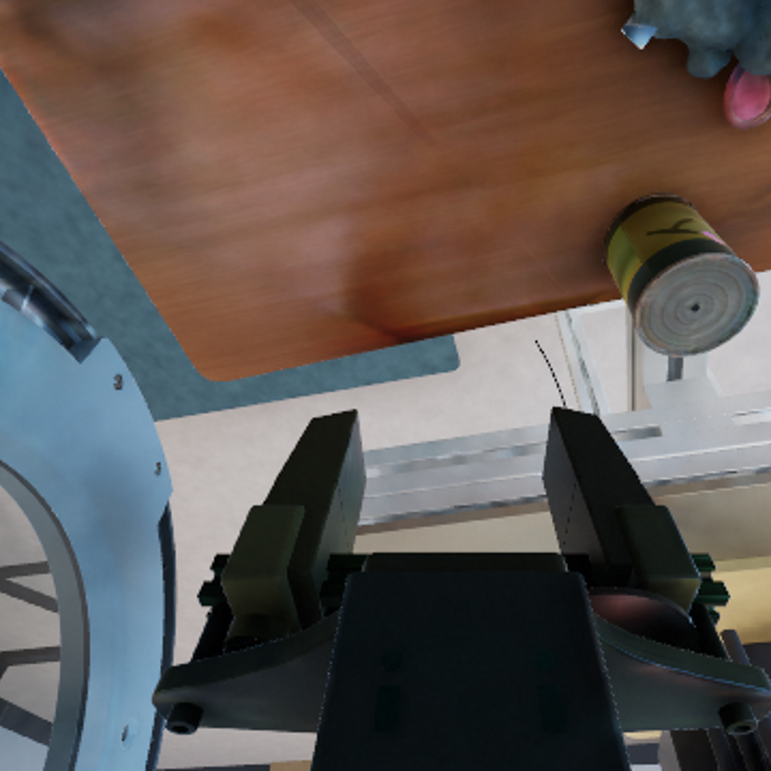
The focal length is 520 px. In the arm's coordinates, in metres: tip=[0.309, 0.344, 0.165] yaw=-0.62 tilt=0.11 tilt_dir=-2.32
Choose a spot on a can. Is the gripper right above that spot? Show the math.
Can: pixel (664, 260)
Going straight down, the gripper lands at: (456, 245)
Gap right in the image ≈ 0.073 m
Gap up in the image ≈ 0.019 m (measured parallel to the ground, though from here the point appears below the landing spot)
Image right, in the arm's axes = (cos(yaw), sin(yaw)) = (cos(-0.62), sin(-0.62)) = (0.814, -0.581)
Image up, in the arm's axes = (-sin(yaw), cos(yaw)) = (0.581, 0.814)
Move = gap right · image right + gap up · image up = 0.073 · (0.814, -0.581) + 0.019 · (0.581, 0.814) = (0.070, -0.027) m
Goal = tip + move = (0.309, 0.344) + (0.070, -0.027) = (0.379, 0.317) m
Length of the move = √(0.070² + (-0.027)²) = 0.075 m
Lined up (within 0.02 m)? 0.075 ≥ 0.02, so no
